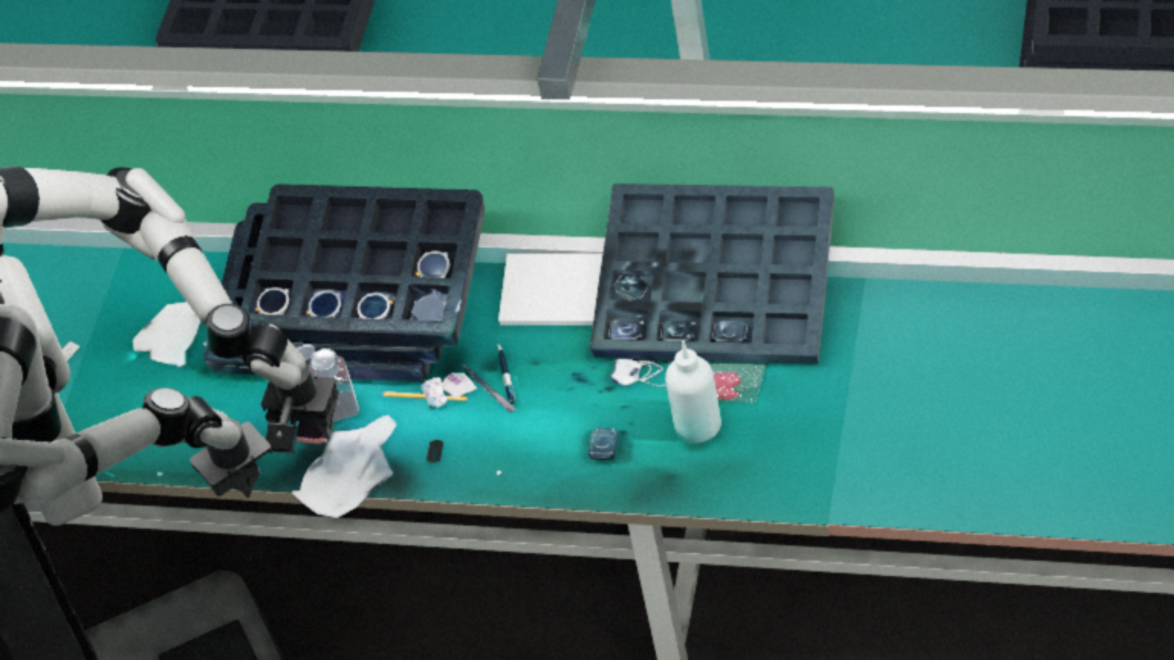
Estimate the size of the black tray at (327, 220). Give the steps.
True span ~ 35.9 cm
Edges: (252, 259), (473, 268)
Span in the image = sqrt((473 - 252)**2 + (268 - 259)**2) = 221 px
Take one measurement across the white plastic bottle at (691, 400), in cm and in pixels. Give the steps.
True span ~ 7.1 cm
Edges: (669, 404), (716, 396)
Span in the image = sqrt((716 - 669)**2 + (404 - 396)**2) = 48 px
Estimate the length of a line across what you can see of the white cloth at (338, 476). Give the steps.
True span ~ 19.5 cm
Edges: (308, 507), (394, 421)
Span in the image = sqrt((394 - 308)**2 + (507 - 421)**2) = 122 px
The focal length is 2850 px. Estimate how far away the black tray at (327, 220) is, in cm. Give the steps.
Depth = focal length * true span / span in the image = 2850 * 35.9 / 221 = 463.0 cm
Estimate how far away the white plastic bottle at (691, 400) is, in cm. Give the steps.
Depth = focal length * true span / span in the image = 2850 * 7.1 / 48 = 421.6 cm
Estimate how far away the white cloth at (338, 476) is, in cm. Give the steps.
Depth = focal length * true span / span in the image = 2850 * 19.5 / 122 = 455.5 cm
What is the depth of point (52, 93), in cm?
498.5
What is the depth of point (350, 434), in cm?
440.9
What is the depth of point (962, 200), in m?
4.523
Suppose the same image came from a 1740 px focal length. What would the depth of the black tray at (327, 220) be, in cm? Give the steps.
Depth = focal length * true span / span in the image = 1740 * 35.9 / 221 = 282.7 cm
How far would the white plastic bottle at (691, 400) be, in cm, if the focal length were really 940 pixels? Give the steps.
Depth = focal length * true span / span in the image = 940 * 7.1 / 48 = 139.0 cm
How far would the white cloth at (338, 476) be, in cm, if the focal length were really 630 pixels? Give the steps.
Depth = focal length * true span / span in the image = 630 * 19.5 / 122 = 100.7 cm
